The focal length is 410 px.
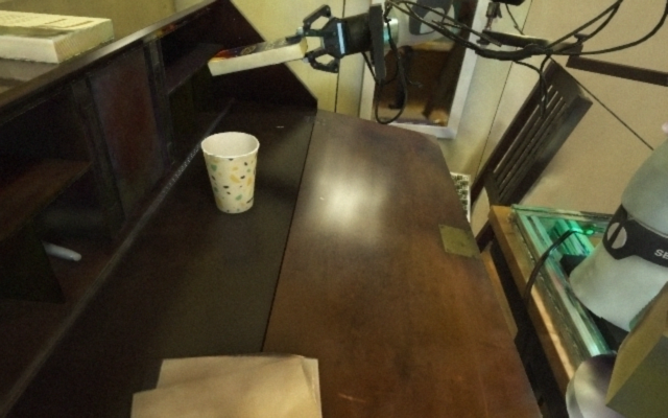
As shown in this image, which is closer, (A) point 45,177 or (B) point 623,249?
(A) point 45,177

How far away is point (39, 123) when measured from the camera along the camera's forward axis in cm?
48.1

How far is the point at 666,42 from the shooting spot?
136.9cm

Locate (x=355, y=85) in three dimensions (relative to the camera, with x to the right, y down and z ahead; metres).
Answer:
(0.079, -0.456, 1.500)

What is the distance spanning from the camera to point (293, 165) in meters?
0.817

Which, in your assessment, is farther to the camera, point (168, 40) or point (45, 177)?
point (168, 40)

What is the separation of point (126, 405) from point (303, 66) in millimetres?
1293

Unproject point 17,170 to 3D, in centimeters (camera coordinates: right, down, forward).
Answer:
(-37.0, -4.5, 47.6)

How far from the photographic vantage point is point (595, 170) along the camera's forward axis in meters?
1.653

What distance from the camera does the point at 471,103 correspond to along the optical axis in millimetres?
1520

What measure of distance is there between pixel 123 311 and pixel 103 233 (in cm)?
14.0

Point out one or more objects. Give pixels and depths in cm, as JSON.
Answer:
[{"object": "chair", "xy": [558, 138], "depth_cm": 96.1}, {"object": "marker", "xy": [55, 249], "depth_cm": 53.3}, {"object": "white patterned coffee cup", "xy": [236, 186], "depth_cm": 63.4}, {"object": "dark cabinet panel", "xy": [141, 143], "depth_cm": 64.7}]

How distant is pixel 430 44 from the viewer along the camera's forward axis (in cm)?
139.2

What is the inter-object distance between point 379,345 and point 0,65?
515mm

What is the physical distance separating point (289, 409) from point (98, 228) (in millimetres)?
371

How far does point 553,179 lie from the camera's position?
1.684 meters

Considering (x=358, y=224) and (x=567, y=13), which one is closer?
(x=358, y=224)

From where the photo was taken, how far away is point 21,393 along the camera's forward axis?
39.8 cm
